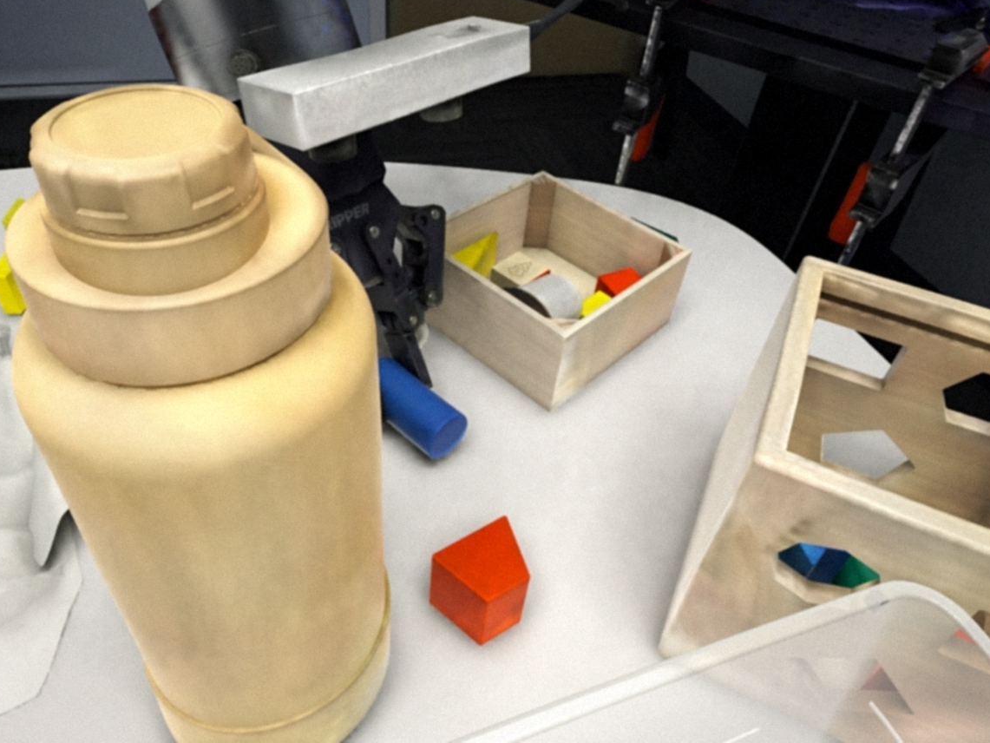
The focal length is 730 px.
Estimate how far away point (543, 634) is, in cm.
33.8
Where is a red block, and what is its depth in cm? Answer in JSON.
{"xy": [493, 594], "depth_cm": 30.6}
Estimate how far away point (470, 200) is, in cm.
62.0
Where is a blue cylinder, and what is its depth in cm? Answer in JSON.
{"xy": [423, 415], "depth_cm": 38.9}
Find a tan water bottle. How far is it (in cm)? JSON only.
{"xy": [277, 559], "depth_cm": 19.3}
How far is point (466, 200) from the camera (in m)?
0.62
